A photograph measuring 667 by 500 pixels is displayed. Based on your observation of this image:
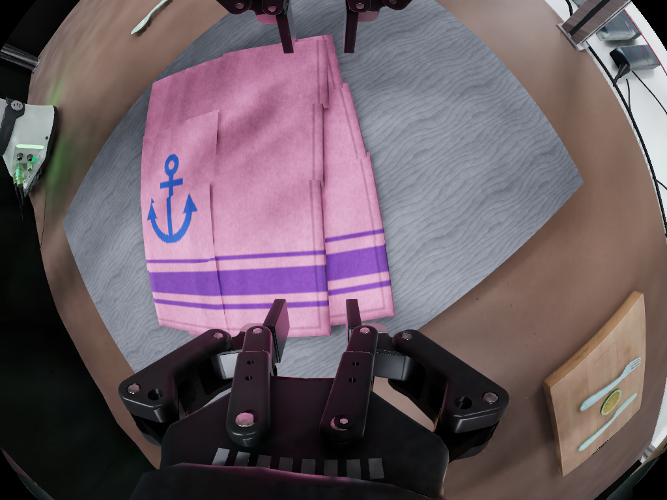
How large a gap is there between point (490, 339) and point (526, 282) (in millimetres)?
83

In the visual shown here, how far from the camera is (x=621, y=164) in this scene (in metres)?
0.224

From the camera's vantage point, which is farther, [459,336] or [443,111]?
[459,336]

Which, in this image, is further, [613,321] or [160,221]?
[613,321]

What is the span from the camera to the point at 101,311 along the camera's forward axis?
0.799 ft

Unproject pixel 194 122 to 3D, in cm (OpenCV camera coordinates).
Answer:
(-11.4, -10.5, 18.2)

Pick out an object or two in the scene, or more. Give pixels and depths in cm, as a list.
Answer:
- light blue fork [584,403]: 23.3 cm

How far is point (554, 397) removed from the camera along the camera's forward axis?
24.7 cm

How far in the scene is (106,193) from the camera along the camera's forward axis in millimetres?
226

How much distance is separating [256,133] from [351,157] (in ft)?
0.243

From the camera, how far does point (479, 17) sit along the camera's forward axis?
235 mm

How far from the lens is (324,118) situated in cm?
18.3

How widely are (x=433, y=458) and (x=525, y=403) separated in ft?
1.262

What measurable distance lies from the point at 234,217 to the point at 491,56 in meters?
0.263

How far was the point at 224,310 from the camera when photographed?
0.192 metres

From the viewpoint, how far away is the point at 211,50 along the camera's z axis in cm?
19.7

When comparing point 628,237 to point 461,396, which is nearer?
point 461,396

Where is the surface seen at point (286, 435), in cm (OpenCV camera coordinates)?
(-1.3, 5.1, 6.0)
